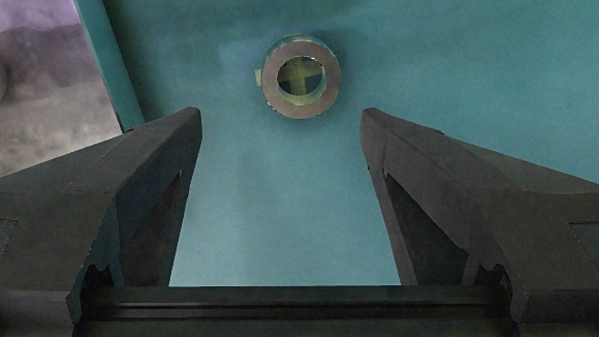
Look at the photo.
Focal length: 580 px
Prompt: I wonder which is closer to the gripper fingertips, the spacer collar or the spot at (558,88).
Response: spacer collar

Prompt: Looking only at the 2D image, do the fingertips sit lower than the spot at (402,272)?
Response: no

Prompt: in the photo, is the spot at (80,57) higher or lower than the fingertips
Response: higher

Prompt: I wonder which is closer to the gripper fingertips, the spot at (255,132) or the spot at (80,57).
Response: spot at (255,132)

